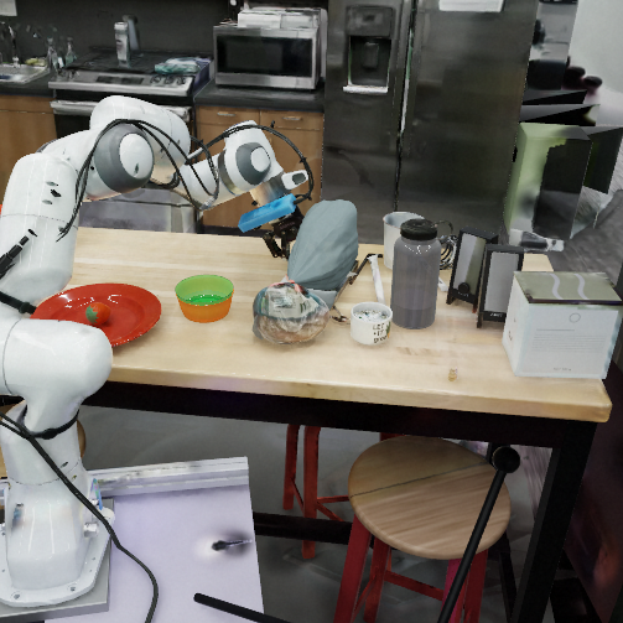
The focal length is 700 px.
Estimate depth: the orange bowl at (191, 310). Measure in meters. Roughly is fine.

approx. 1.4 m

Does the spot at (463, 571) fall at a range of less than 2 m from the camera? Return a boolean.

true

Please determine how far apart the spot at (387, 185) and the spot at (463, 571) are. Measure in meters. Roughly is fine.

approx. 2.8 m

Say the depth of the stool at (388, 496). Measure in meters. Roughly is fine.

approx. 1.5 m

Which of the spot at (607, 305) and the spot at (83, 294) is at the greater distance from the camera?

the spot at (83, 294)

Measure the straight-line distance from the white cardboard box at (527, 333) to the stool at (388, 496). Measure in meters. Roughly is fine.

approx. 0.5 m

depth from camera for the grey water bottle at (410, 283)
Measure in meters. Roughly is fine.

approx. 1.4 m

